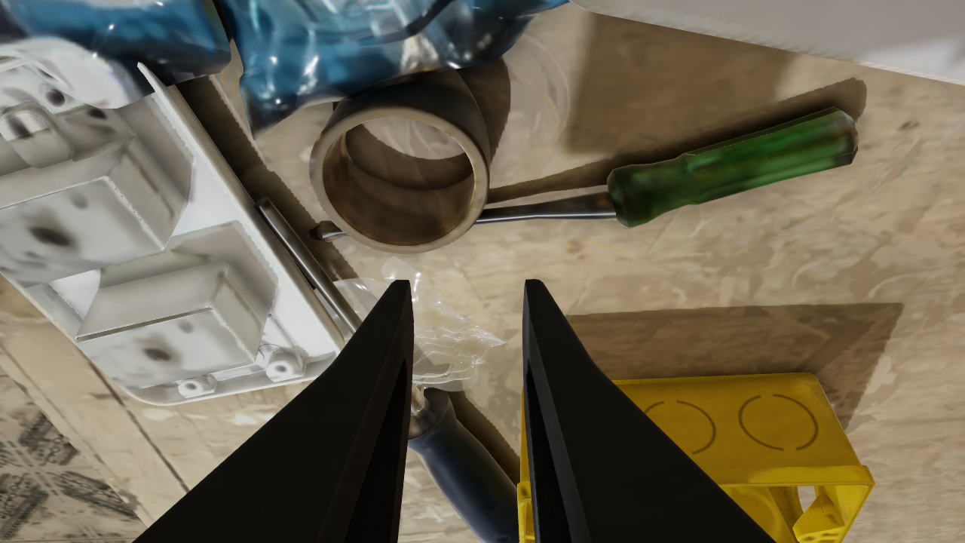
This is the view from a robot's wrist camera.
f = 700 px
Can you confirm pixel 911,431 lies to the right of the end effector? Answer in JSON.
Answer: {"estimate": true}
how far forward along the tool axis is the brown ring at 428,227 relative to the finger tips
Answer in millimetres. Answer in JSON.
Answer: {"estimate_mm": 46}
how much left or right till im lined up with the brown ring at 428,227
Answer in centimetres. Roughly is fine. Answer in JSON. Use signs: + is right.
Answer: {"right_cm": -1}
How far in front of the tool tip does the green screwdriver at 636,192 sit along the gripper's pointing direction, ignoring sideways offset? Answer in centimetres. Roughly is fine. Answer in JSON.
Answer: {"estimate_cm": 5}
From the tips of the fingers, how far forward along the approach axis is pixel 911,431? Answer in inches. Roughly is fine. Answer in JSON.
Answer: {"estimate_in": 2}
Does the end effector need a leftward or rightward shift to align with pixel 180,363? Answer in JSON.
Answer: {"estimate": "left"}
